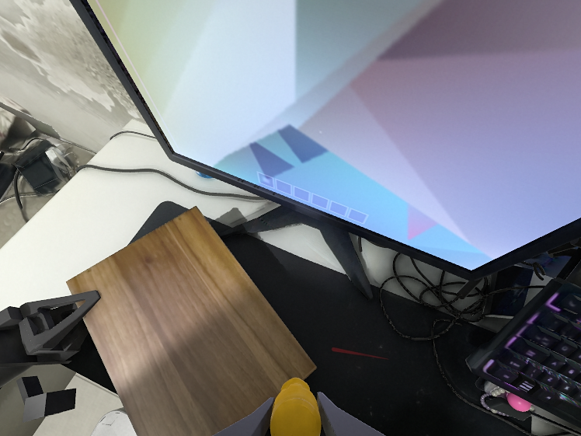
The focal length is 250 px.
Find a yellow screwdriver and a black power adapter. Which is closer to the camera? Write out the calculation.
Yellow screwdriver: at (295, 400), depth ≈ 11.8 cm
Black power adapter: at (33, 169), depth ≈ 71.7 cm
Depths: 11.8 < 71.7
Closer: yellow screwdriver
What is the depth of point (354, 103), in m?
0.216
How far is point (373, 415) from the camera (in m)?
0.365
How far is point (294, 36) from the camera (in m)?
0.190
